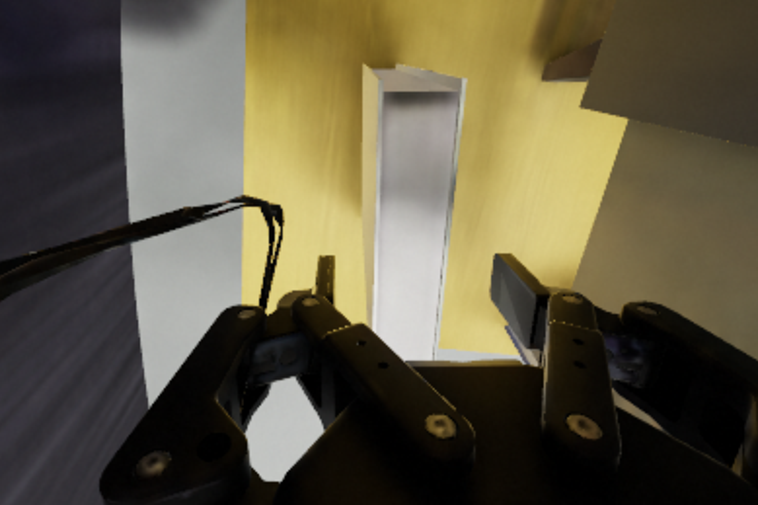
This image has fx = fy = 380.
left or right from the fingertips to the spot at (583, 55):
right
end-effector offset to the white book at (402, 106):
left: 1 cm, up: 7 cm and forward: 1 cm
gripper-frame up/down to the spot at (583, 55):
up: 11 cm
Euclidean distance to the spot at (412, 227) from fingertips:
2 cm
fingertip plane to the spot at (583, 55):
20 cm
